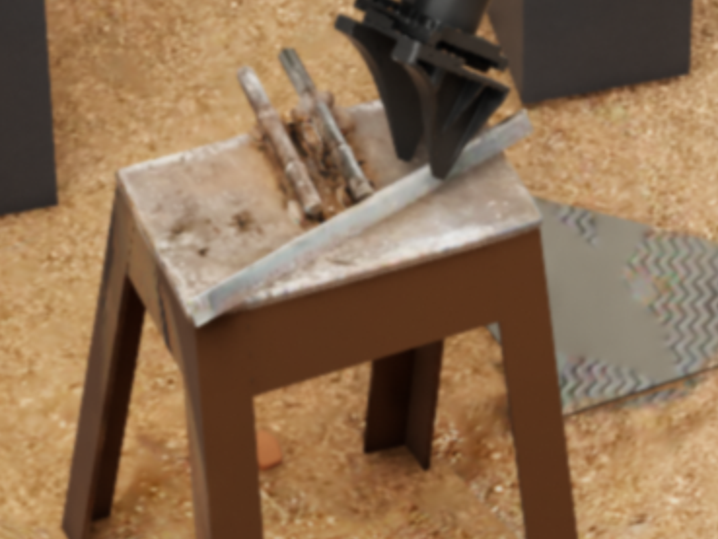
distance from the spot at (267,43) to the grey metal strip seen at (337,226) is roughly 0.8 meters
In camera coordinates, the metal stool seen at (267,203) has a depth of 4.3 meters.
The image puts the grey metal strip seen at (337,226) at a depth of 4.3 meters.
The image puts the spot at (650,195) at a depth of 4.9 meters.
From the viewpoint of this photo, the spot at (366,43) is 4.3 meters away.
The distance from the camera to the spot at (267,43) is 5.0 meters.
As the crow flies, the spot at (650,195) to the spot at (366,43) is 0.7 meters.
